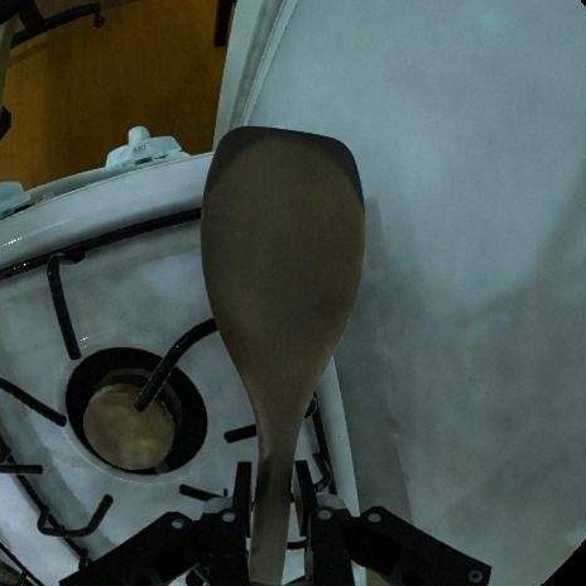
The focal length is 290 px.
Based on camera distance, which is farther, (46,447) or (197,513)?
(197,513)

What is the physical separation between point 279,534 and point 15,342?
0.681ft

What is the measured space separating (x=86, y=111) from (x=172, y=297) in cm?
126.7

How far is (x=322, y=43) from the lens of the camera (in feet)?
0.456

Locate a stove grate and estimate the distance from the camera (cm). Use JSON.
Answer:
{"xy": [61, 307], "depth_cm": 9.9}

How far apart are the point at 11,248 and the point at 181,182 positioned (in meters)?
0.111

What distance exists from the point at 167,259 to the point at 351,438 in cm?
30.8

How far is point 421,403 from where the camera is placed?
178 mm

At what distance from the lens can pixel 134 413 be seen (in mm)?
145

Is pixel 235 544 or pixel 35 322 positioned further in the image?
pixel 35 322

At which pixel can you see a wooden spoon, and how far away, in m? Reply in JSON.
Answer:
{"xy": [308, 191], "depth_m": 0.118}

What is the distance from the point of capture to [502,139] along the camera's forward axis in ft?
0.251

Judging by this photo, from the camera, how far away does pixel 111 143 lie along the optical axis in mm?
870

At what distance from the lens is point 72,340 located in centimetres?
10.2

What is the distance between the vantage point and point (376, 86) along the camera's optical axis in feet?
0.398

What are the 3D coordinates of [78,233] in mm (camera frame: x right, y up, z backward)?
(-114, 31, -122)

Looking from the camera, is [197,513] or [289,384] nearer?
[289,384]

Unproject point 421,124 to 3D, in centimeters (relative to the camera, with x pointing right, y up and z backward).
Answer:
(6.2, 7.6, -10.9)

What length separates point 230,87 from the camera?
320 mm
